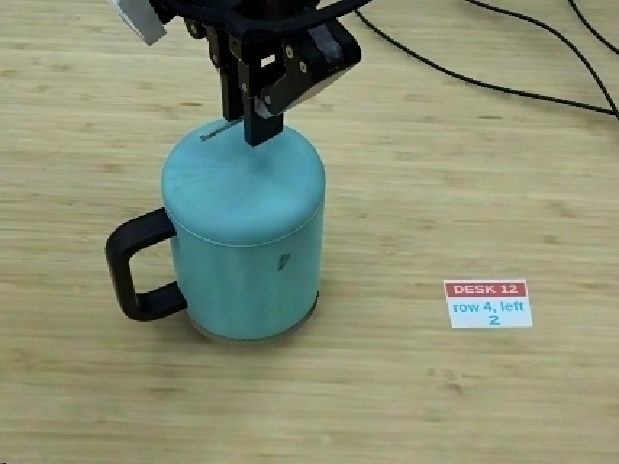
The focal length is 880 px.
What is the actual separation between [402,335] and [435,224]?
9.4cm

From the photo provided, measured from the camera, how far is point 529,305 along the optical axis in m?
0.567

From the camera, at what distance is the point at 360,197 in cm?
62.0

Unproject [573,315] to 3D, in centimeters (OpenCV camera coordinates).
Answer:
(16.9, 5.3, 56.3)

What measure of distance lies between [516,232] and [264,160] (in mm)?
209

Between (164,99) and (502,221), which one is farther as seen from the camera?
(164,99)

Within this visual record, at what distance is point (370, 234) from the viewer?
1.969 ft

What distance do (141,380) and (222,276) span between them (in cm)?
9.3

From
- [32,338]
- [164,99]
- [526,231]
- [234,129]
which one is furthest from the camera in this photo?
[164,99]

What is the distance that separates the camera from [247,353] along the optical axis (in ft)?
1.773

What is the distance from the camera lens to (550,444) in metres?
0.508

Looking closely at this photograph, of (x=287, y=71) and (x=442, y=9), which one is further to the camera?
(x=442, y=9)

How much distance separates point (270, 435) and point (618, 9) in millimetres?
493

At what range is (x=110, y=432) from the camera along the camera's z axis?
0.506 meters

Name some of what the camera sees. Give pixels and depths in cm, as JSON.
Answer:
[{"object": "teal mug", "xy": [216, 231], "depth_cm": 45.7}]

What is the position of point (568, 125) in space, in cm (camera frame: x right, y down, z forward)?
(19.7, -8.1, 67.0)

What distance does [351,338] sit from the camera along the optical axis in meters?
0.549

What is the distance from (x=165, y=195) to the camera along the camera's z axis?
1.551 feet
